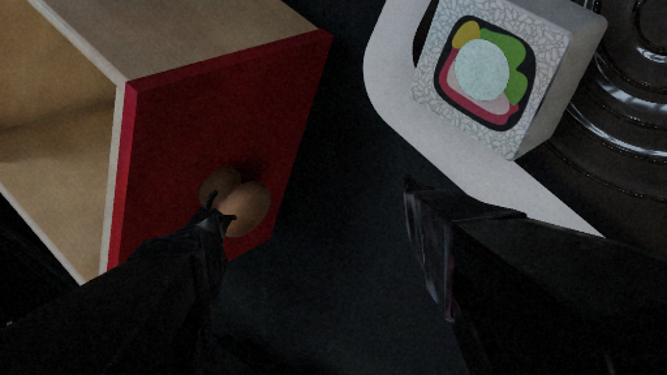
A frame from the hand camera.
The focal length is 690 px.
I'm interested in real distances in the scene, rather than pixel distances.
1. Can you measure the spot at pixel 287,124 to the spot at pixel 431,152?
about 7.8 cm
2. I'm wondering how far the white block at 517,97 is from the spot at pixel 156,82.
about 10.7 cm
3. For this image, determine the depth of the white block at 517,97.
about 16.9 cm
